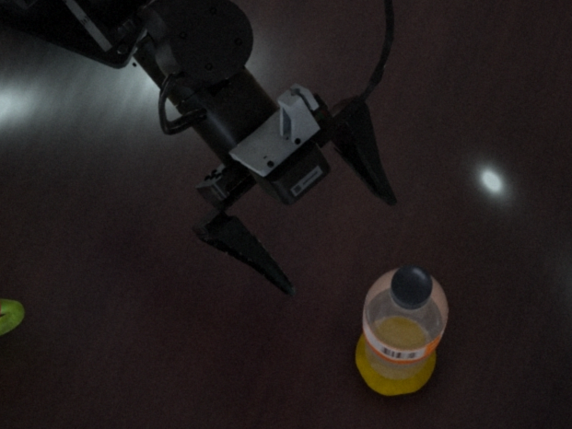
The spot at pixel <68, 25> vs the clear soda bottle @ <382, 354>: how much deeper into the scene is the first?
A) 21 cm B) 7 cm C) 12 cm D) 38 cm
A) 21 cm
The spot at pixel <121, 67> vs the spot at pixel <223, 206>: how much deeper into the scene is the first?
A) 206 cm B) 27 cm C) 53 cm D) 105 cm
B) 27 cm
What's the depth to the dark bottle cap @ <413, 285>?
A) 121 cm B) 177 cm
A) 121 cm
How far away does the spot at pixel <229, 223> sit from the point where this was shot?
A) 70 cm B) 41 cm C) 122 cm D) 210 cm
C) 122 cm
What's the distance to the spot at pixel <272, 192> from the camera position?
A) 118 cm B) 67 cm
A) 118 cm
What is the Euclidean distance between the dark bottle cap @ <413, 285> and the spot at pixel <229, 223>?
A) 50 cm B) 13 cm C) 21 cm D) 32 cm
B) 13 cm
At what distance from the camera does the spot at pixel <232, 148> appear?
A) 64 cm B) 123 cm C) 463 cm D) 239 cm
B) 123 cm
